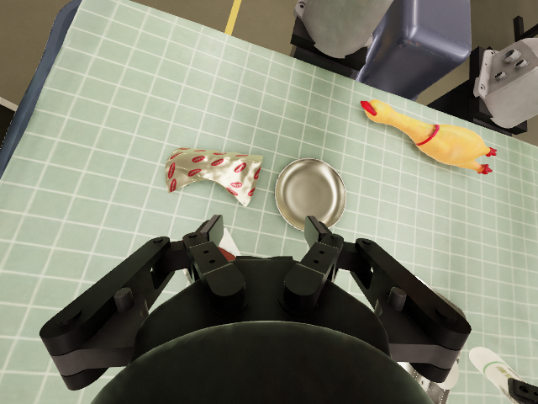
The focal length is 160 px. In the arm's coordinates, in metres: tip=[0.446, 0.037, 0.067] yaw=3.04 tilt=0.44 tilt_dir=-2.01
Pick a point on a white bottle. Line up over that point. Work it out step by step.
White bottle: pixel (488, 358)
Going straight down, the gripper lands at: (252, 222)
Error right in the picture ≈ 0.331 m
Error up in the picture ≈ -0.185 m
Picture right, in the arm's axes = (cos(yaw), sin(yaw)) = (cos(3.04), sin(3.04)) = (-0.995, 0.101)
Picture up, in the arm's axes = (-sin(yaw), cos(yaw)) = (-0.101, -0.995)
Move = error right * picture right + error up * picture up = 0.331 * (-0.995, 0.101) + (-0.185) * (-0.101, -0.995) = (-0.311, 0.218) m
Target = tip + move = (0.446, 0.037) + (-0.311, 0.218) = (0.135, 0.255) m
Distance to move = sqrt((-0.311)^2 + 0.218^2) = 0.380 m
Lined up already (within 0.02 m)? 0.380 >= 0.02, so no
